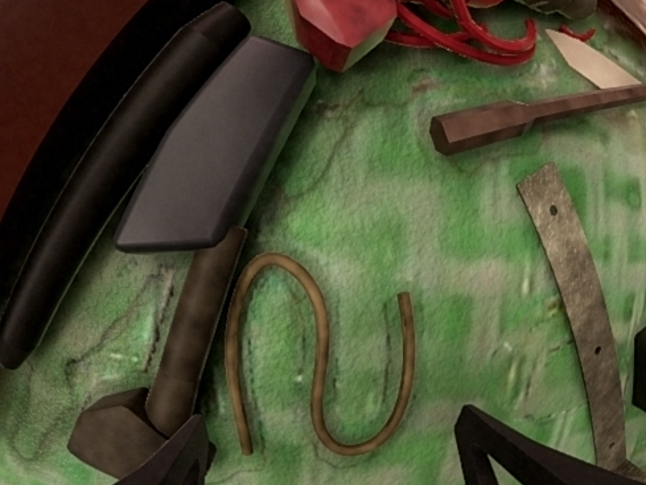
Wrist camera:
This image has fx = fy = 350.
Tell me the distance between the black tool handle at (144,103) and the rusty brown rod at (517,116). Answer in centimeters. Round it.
~15 cm

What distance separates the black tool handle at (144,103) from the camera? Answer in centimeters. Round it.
~10 cm

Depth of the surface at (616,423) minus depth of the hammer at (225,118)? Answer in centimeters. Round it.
~4 cm

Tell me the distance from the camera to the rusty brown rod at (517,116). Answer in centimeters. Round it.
~13 cm

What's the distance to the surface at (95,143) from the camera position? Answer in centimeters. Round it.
~10 cm

